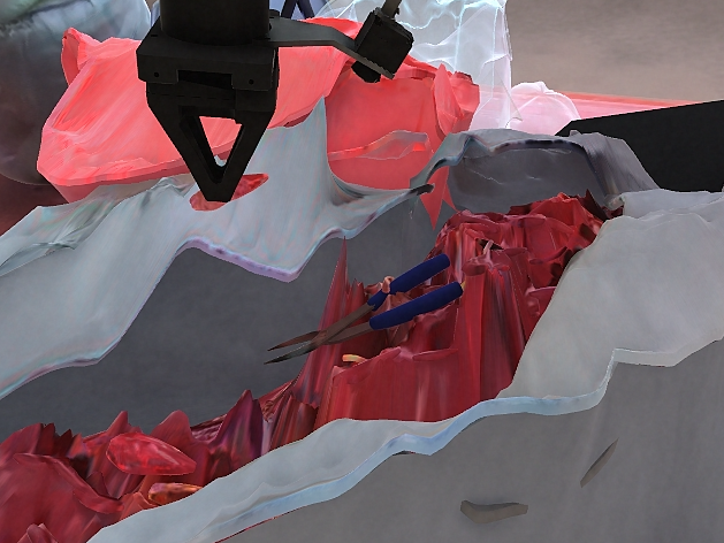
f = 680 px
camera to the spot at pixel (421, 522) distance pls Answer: 32.7 centimetres
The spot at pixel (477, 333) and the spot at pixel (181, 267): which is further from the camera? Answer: the spot at pixel (181, 267)
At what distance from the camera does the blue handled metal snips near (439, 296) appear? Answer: 48.0 centimetres
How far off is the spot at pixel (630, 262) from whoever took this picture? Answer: 40.2 centimetres
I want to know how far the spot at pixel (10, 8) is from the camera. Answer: 151.4 centimetres
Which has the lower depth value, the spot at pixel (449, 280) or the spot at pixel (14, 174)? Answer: the spot at pixel (449, 280)
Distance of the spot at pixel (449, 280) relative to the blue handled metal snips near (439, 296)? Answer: 5.1 centimetres
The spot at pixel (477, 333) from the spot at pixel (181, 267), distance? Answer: 28.8 centimetres
